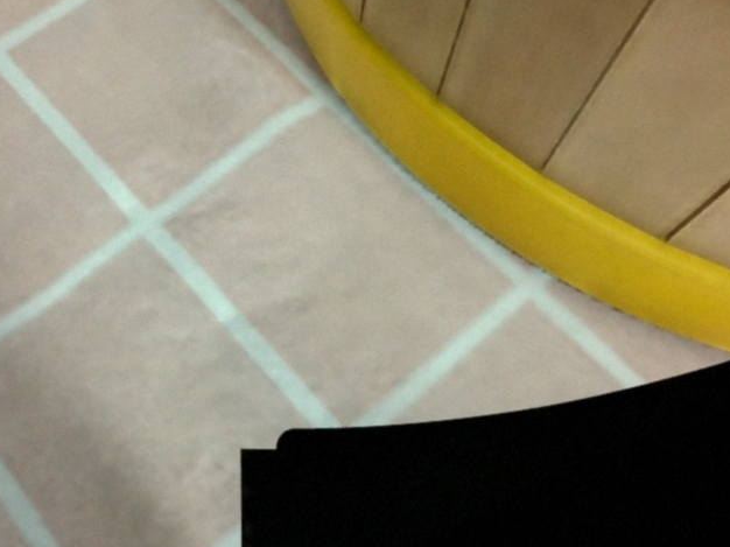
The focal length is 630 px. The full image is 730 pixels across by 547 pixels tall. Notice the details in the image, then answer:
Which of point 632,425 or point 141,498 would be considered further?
point 141,498

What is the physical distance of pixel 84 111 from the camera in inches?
4.23

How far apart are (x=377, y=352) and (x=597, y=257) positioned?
1.33 inches

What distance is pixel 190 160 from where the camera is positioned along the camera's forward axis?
104 mm

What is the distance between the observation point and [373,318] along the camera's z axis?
95 millimetres

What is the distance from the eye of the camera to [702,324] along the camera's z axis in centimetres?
9.6

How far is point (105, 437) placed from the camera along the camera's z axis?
8.4 cm

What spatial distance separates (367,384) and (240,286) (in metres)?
0.03

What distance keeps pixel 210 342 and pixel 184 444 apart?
0.051 feet

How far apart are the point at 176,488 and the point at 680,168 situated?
0.244 feet

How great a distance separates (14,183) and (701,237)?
0.334 feet

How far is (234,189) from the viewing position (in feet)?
0.33

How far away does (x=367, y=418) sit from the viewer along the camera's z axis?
0.09 metres

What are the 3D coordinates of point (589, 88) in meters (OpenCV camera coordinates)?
(0.025, -0.021, 0.077)

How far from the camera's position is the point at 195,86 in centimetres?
11.0

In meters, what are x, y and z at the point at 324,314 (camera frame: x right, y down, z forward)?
(-0.006, 0.006, 0.095)

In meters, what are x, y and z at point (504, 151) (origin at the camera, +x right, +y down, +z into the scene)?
(0.019, -0.017, 0.093)

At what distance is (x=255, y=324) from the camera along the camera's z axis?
92 millimetres

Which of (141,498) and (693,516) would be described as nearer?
(693,516)

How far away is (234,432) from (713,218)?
0.07m

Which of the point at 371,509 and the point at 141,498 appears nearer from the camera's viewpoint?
the point at 371,509
